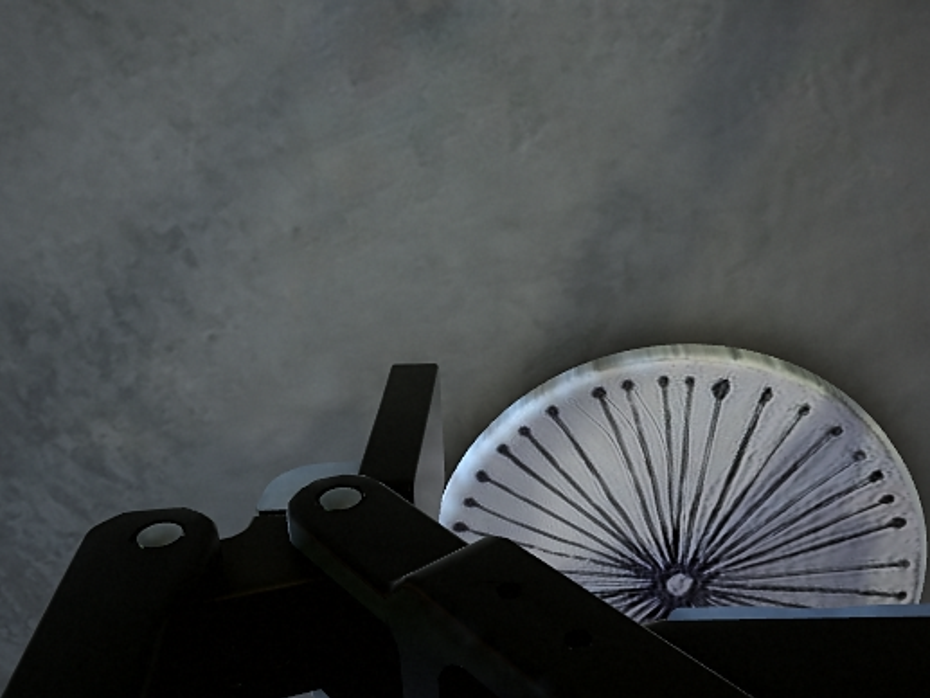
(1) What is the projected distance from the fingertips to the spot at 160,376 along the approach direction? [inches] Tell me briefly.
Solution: About 1.0 in.
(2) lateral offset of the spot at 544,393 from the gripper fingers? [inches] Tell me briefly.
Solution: Should be 1.0 in left.
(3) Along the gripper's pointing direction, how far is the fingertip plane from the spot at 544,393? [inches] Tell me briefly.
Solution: 0.7 in.
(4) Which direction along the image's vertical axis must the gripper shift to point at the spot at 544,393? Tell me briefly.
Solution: Down, toward the spot at 544,393.
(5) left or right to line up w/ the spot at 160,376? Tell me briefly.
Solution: From what I can see, left.
